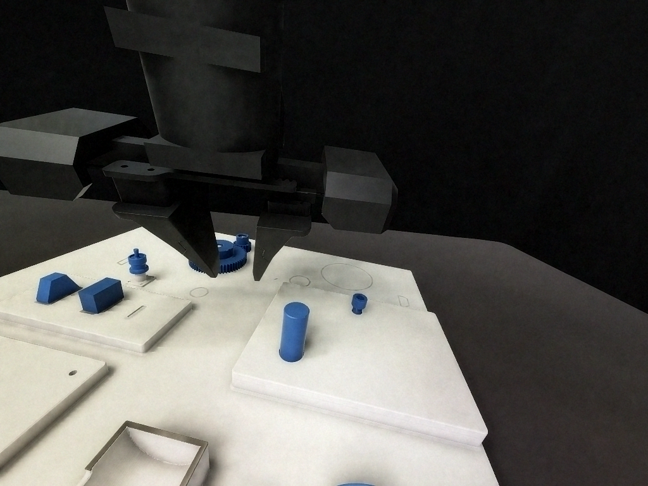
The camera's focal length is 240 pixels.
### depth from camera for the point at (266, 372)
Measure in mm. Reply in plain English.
Seen from the camera, the point at (266, 372) lies at a depth of 145 mm.

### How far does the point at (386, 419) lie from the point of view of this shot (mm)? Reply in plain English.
Relative to the camera, the point at (386, 419) sits at a depth of 138 mm.

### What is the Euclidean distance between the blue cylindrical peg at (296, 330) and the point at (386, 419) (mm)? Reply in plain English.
Straight-line distance, the blue cylindrical peg at (296, 330) to the point at (386, 419): 72 mm.

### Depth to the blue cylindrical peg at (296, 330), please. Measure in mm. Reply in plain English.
In camera coordinates, the blue cylindrical peg at (296, 330) has a depth of 145 mm.

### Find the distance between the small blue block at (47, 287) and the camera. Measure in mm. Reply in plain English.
The small blue block at (47, 287) is at a depth of 175 mm.

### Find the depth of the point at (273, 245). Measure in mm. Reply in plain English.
The point at (273, 245) is at a depth of 140 mm.

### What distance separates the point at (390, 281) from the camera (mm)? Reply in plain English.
The camera depth at the point at (390, 281) is 300 mm.

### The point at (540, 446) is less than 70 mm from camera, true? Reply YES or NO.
NO.

